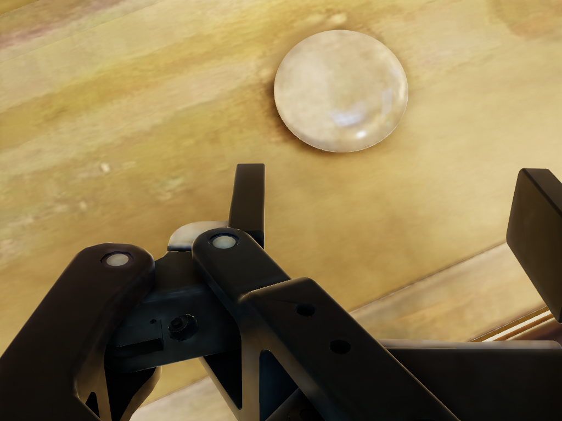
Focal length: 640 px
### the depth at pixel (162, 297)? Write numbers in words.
one hundred twelve millimetres

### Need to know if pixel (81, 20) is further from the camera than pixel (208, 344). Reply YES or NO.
YES

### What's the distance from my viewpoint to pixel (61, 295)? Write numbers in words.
one hundred two millimetres

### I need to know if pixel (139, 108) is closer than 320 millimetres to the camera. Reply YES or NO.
YES

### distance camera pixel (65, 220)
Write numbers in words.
two hundred twenty-four millimetres

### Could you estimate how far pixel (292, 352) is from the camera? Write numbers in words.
eighty-six millimetres

